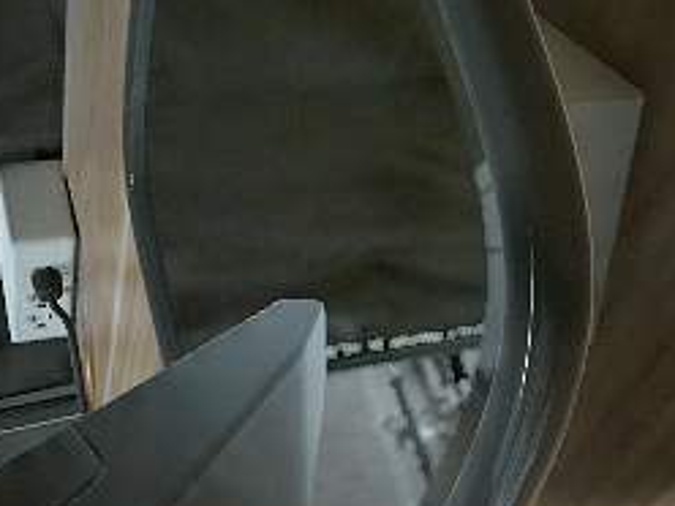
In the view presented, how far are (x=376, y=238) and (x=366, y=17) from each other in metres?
0.027

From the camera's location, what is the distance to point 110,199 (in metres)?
0.706

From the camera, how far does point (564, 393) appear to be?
0.114 meters

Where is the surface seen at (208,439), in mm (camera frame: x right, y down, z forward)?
(-8, 12, 76)

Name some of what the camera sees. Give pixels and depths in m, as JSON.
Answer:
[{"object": "white power socket box", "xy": [28, 259], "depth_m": 0.846}]

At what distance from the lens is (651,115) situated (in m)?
0.188

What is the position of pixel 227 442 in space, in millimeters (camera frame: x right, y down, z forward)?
(-7, 12, 77)

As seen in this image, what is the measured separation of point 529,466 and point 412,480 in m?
0.031

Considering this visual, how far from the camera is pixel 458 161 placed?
0.401 ft

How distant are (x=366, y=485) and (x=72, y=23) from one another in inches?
24.69

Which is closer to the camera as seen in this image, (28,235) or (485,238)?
(485,238)

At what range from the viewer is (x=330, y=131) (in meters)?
0.158

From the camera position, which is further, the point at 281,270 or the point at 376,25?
the point at 281,270

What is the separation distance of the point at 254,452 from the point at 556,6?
148 millimetres

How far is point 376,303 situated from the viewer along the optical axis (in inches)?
5.95

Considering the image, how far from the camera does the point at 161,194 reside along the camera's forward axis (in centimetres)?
27.1

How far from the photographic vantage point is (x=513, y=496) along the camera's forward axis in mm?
123

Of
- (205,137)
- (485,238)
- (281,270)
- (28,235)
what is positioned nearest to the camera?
(485,238)
